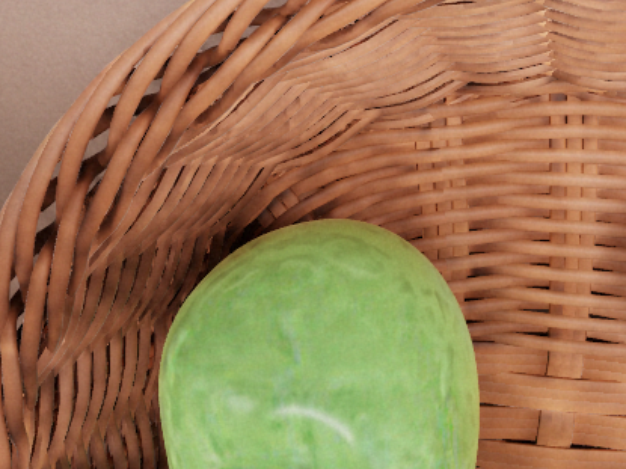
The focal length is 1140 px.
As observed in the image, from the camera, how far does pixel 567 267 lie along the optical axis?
25.8 cm

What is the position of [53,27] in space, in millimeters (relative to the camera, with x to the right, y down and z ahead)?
(-60, -48, 274)

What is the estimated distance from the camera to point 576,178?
0.826 ft

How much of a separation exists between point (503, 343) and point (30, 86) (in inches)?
4.97

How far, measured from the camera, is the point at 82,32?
274mm

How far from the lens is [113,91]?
7.87 inches

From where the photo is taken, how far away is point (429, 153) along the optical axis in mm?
254

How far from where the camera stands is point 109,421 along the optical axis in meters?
0.256

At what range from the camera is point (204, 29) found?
19.6cm

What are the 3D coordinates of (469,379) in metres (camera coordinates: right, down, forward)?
(0.032, 0.029, 0.226)

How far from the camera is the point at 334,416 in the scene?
0.636ft

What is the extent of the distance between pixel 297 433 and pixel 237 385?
0.044 ft
